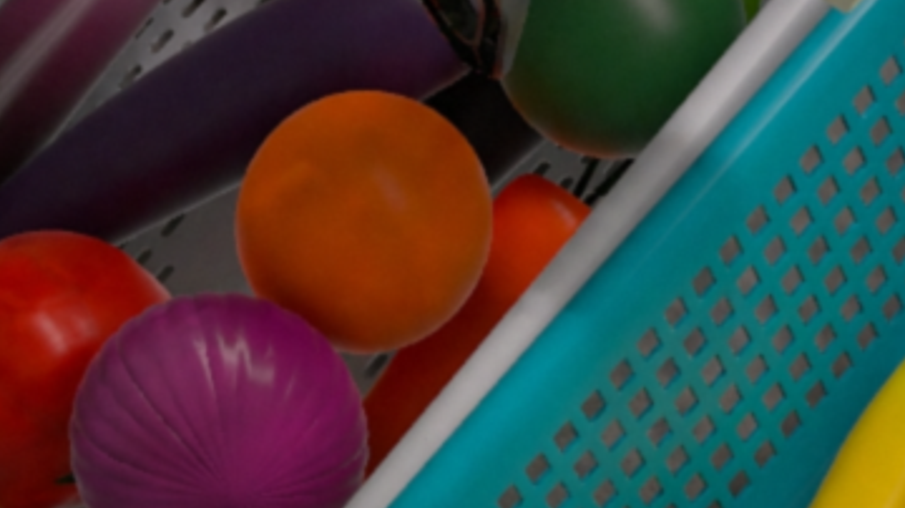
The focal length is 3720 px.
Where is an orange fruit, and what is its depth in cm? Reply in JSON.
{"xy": [368, 220], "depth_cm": 94.8}
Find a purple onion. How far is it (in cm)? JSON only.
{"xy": [184, 413], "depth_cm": 92.6}
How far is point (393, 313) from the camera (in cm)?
95.7
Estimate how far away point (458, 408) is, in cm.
89.7
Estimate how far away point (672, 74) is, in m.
0.960
